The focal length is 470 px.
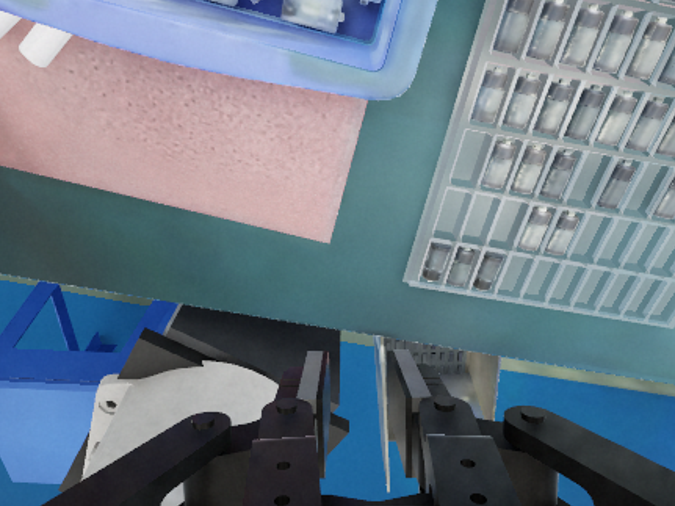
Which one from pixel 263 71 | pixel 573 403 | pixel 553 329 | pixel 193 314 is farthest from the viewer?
pixel 573 403

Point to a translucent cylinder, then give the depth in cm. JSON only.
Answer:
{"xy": [649, 124], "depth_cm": 24.1}

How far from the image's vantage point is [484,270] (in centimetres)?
28.5

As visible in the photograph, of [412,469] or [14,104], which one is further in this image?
[14,104]

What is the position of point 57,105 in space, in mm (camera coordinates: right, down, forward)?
(-150, -79, 250)

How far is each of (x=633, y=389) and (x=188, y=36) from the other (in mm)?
1560

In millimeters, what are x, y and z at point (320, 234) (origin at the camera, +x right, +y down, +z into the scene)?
(-11, -11, 286)

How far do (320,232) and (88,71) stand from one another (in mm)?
150

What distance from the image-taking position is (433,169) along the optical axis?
26.7 centimetres

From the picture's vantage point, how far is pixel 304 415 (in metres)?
0.108

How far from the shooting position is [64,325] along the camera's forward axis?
110.7 centimetres

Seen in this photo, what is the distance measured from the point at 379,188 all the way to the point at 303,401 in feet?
0.582

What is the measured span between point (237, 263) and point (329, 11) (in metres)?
0.156

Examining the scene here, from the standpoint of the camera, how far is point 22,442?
2.766 feet

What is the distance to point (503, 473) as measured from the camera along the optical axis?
0.254 ft

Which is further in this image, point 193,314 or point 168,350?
point 193,314

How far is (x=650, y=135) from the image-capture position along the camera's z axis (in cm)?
24.3

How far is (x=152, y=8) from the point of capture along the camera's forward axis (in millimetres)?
176
